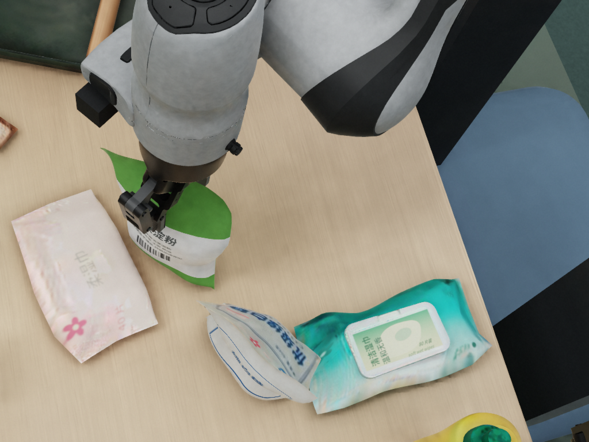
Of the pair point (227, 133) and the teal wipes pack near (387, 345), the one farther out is the teal wipes pack near (387, 345).
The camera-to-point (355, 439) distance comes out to 92.2 cm.
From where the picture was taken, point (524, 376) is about 118.8 cm away.
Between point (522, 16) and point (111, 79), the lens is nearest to point (111, 79).
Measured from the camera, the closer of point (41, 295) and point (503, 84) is point (41, 295).
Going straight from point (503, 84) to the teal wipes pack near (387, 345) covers 127.2 cm.
